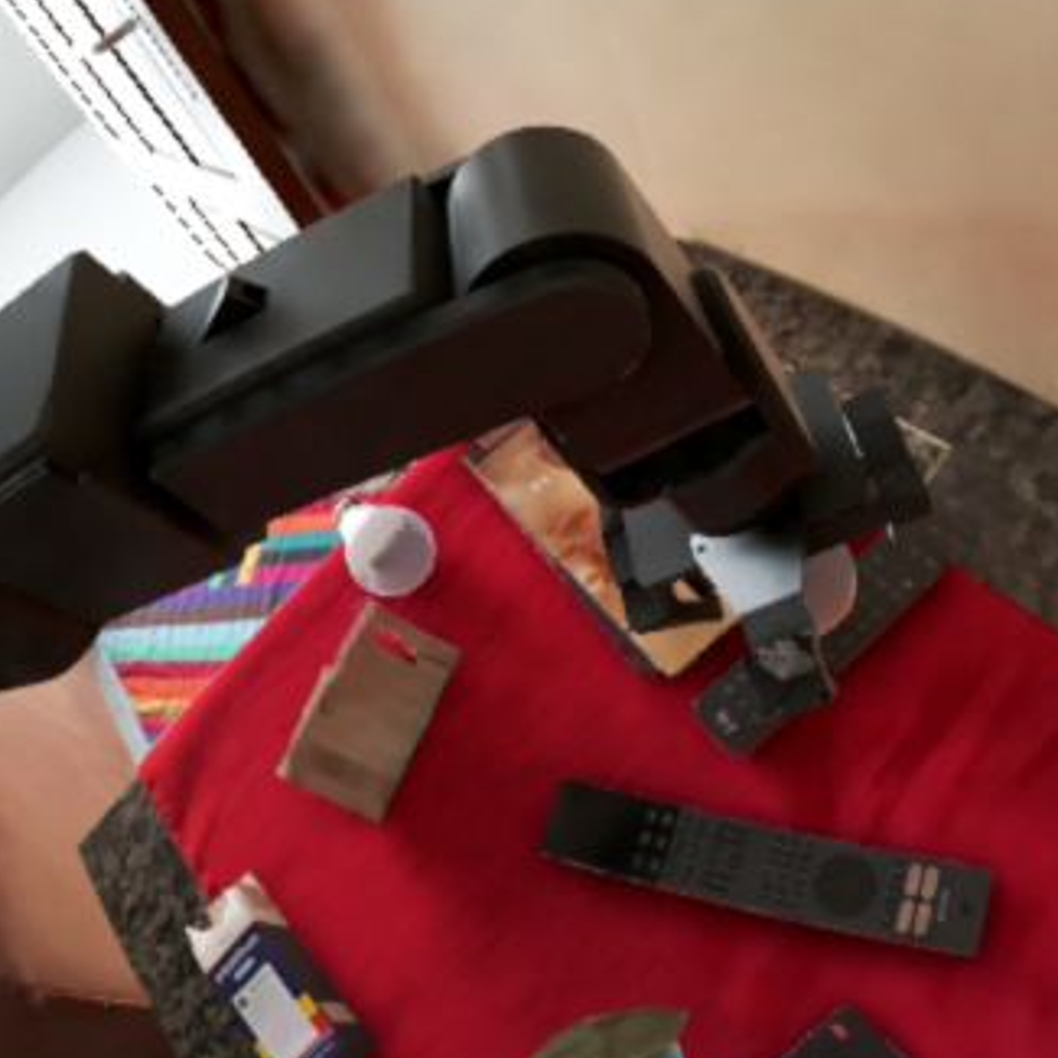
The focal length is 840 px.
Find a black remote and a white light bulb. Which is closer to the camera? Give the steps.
Black remote: pixel (760, 874), depth ≈ 38.5 cm
White light bulb: pixel (392, 561), depth ≈ 50.8 cm
Compare the depths: 38.5 < 50.8
Answer: black remote
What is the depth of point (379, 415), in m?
0.22
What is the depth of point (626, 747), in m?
0.46
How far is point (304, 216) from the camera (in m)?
0.88
